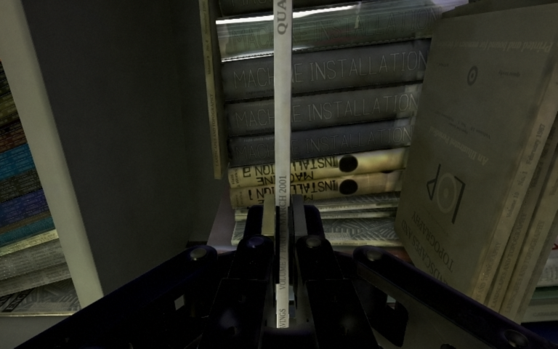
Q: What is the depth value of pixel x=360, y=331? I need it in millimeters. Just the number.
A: 63
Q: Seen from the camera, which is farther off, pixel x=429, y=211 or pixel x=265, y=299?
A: pixel x=429, y=211
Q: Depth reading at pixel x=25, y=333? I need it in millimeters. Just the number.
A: 396
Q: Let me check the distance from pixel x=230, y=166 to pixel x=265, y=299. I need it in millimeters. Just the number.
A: 328
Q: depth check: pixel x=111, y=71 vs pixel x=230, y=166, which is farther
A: pixel x=230, y=166
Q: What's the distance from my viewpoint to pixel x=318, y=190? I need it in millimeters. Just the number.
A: 390
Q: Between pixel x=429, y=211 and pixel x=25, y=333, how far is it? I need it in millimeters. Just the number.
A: 516
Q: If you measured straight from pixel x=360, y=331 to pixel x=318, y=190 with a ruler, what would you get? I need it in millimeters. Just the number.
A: 330
